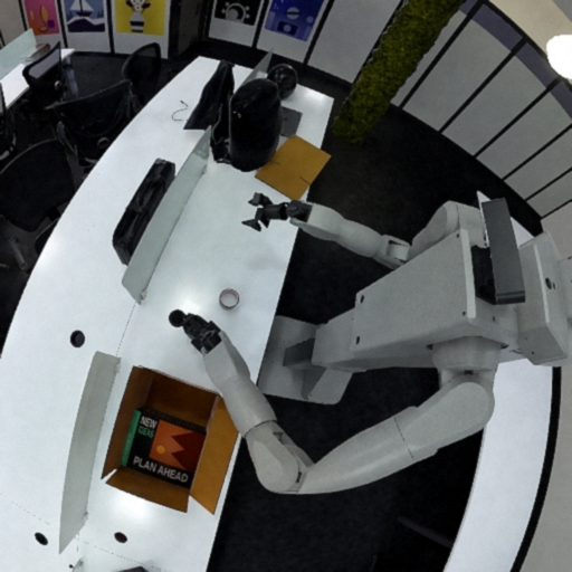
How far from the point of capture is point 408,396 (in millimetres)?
2151

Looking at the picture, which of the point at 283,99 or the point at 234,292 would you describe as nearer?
the point at 234,292

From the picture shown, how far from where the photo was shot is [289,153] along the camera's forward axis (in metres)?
1.614

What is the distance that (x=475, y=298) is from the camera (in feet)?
1.292

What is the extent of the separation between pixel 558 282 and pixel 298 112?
1907 mm

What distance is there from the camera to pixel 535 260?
0.399m

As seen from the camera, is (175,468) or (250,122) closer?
(175,468)

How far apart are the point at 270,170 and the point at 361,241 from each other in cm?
82.1

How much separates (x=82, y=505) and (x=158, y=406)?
1.958 ft

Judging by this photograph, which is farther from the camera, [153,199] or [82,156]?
[82,156]

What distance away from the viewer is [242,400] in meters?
0.660

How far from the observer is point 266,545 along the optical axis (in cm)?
147.1

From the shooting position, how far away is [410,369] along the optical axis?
2.235 m

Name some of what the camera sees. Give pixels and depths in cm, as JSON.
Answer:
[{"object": "flat brown cardboard sheet", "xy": [296, 156], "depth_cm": 162.0}, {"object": "brown cardboard box", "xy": [225, 438], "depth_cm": 80.1}, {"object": "office chair", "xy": [50, 189], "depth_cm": 119.0}, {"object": "black backpack", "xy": [247, 110], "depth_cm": 113.3}, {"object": "frosted glass divider", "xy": [165, 213], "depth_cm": 107.4}]

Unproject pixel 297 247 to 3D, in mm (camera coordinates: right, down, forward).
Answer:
(95, -311, 2292)

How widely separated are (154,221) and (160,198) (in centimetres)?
15.7

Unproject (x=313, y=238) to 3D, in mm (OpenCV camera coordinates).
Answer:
(229, -397, 2362)

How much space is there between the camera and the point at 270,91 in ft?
3.948
